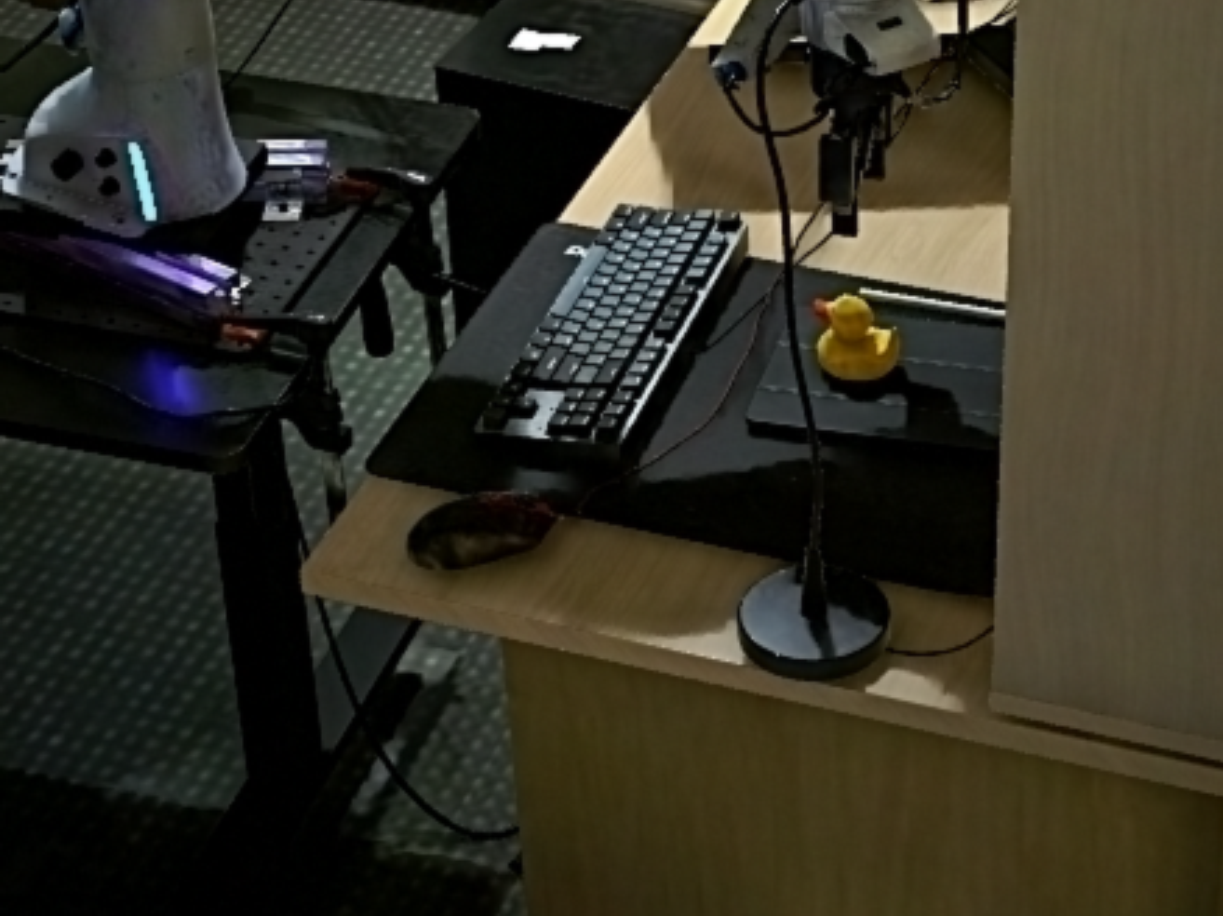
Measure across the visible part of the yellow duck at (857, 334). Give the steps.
Physical size: about 7.1 cm
Opposite edges: (857, 296), (857, 379)
Size in the image = 379 - 296 = 83 px
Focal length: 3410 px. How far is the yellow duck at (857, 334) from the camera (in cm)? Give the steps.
Depth = focal length * physical size / size in the image = 3410 * 7.1 / 83 = 291.7 cm
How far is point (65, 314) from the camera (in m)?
3.053
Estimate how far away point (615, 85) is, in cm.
394.5
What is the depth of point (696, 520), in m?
2.780
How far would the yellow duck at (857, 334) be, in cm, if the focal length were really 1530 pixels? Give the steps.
Depth = focal length * physical size / size in the image = 1530 * 7.1 / 83 = 130.9 cm
